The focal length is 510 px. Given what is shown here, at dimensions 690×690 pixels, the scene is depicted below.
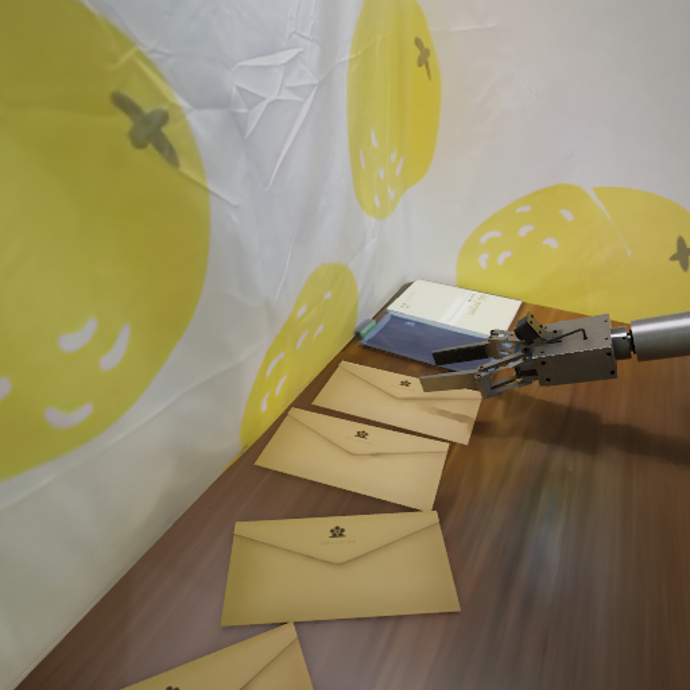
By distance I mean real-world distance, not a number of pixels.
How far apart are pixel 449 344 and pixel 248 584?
0.464 meters

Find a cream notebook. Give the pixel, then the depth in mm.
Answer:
[466,316], 860 mm

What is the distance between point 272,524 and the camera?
0.523m

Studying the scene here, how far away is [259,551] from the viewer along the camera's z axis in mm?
498

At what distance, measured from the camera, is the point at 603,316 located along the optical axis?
594 millimetres

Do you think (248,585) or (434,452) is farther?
(434,452)

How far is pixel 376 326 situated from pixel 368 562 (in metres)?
0.424

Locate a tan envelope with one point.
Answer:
(361, 582)

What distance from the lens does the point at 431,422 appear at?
649 millimetres

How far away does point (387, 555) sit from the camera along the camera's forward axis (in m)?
0.492

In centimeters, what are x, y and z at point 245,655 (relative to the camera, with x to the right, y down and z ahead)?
(-8.2, 25.6, 41.7)

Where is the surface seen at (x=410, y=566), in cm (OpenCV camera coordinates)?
(6.2, 21.1, 48.2)

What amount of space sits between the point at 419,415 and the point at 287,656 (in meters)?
0.328

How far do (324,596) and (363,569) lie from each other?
0.045 m

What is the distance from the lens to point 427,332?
2.686ft

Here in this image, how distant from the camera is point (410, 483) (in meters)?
0.566

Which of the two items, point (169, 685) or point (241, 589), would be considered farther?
point (241, 589)

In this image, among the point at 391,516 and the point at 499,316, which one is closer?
the point at 391,516

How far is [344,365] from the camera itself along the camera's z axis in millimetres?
753
